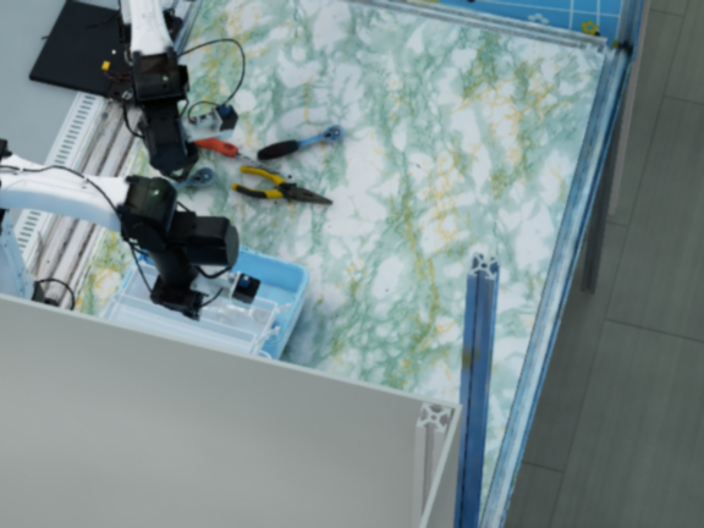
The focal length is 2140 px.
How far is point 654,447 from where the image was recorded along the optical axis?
406.0 cm

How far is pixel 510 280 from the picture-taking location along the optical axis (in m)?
3.358

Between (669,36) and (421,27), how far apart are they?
3.796 ft

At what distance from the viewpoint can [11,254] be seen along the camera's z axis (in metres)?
3.044

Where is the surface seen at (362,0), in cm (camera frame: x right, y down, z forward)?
(1.8, -46.0, 373.4)

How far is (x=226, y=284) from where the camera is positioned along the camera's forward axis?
3.013 m

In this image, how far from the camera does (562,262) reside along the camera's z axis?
3.410m

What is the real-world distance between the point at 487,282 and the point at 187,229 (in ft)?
2.580

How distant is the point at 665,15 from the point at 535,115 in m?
1.249

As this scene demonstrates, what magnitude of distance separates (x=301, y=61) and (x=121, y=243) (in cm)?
47.4

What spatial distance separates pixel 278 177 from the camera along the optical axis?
345.9 cm

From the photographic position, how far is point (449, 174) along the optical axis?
348.2 cm

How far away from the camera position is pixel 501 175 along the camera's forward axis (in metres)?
3.480

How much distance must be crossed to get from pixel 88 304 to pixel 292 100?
20.39 inches

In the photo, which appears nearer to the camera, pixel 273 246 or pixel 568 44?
pixel 273 246

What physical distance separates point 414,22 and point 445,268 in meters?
0.521

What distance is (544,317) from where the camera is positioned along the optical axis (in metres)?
3.350

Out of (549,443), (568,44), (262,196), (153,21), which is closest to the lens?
(153,21)

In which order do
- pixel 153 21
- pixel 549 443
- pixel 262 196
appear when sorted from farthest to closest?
pixel 549 443, pixel 262 196, pixel 153 21

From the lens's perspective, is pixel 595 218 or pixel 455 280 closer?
pixel 455 280

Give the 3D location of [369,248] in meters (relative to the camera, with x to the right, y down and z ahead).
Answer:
(0.028, -0.024, 3.395)

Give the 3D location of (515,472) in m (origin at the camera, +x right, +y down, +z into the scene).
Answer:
(0.245, 0.313, 3.209)

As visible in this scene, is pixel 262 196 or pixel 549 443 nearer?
pixel 262 196
